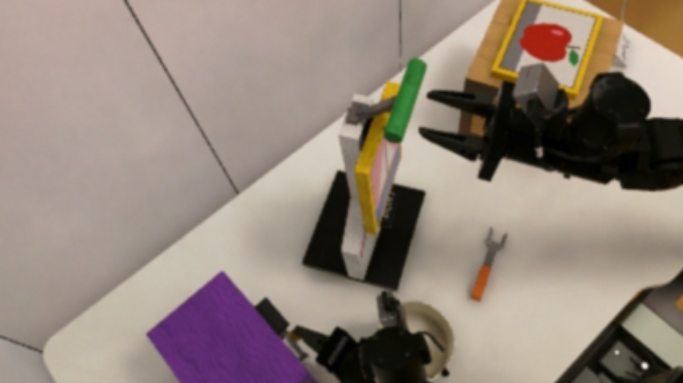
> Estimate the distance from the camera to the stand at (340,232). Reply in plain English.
Maybe 35.7 inches.
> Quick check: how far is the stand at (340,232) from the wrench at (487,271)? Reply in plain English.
Roughly 9.6 inches.
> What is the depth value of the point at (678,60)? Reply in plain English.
That's 39.8 inches.
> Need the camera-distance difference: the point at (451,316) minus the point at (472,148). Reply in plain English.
Roughly 10.2 inches.
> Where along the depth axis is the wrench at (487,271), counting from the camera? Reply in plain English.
Approximately 33.2 inches.
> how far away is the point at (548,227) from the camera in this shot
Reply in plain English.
34.9 inches, roughly.
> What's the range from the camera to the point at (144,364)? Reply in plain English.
Close to 33.8 inches.
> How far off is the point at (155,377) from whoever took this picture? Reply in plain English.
Roughly 33.3 inches from the viewpoint.
